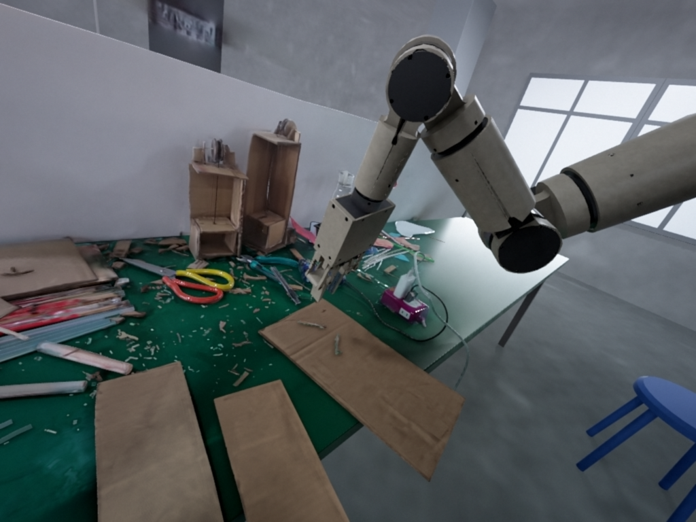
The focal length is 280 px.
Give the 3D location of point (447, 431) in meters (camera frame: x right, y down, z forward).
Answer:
(0.147, 0.253, 0.413)

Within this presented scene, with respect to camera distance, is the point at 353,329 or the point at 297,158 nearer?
the point at 353,329

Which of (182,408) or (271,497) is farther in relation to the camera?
(182,408)

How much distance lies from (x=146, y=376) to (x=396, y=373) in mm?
383

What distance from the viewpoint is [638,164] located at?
325 mm

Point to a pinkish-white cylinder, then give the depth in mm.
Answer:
(103, 360), 379 mm

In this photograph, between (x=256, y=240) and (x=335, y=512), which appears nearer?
(x=335, y=512)

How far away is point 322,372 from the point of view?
461 mm

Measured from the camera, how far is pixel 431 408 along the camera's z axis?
0.45 metres

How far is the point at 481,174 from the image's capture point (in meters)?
0.29

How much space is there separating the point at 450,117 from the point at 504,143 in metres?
0.07

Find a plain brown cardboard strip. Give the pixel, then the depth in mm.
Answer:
[155,485], 281 mm

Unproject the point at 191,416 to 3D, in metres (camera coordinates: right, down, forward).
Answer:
(-0.194, 0.193, 0.346)

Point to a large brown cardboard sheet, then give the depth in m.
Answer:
[397,412], 0.425 m

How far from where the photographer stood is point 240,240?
712 millimetres

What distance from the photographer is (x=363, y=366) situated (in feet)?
1.62

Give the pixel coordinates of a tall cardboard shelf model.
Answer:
[264, 150]

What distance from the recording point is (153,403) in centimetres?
35.0

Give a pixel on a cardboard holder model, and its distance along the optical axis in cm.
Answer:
[209, 185], 66.5 cm

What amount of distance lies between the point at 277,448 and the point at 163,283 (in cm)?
41.3

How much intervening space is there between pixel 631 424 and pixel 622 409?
22.4 cm

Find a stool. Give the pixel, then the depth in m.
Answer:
(683, 417), 0.981 m

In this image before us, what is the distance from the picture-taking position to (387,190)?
30.2 centimetres
